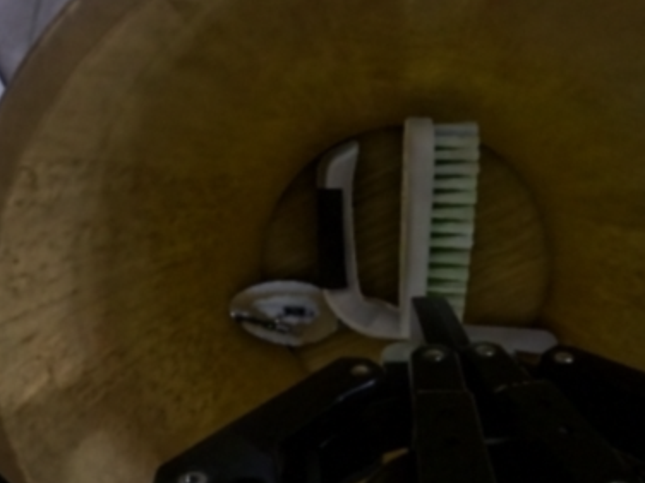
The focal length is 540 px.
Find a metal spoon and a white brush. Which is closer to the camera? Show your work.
Metal spoon: pixel (278, 322), depth ≈ 26.4 cm
White brush: pixel (434, 228), depth ≈ 22.6 cm
Compare the depths: 22.6 < 26.4
Closer: white brush
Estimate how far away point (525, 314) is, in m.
0.285
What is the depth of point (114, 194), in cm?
15.9
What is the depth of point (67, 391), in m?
0.165
